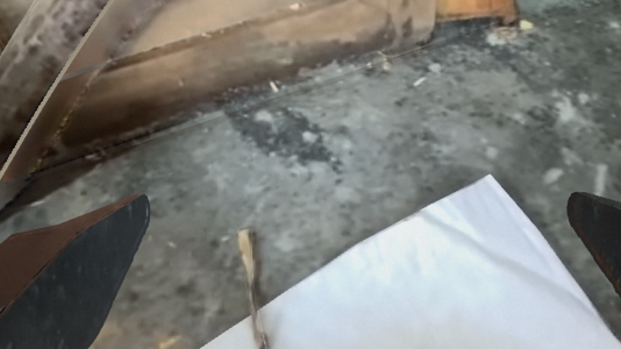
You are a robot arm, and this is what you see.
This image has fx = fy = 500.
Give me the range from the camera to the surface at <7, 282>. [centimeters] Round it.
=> 7 centimeters.
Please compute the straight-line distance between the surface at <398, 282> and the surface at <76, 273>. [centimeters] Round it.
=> 28 centimeters.
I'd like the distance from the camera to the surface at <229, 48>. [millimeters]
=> 389 millimeters.
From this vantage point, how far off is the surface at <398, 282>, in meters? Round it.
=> 0.35 meters.
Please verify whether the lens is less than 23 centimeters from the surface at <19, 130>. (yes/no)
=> No.
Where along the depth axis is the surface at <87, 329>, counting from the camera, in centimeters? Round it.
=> 9 centimeters.
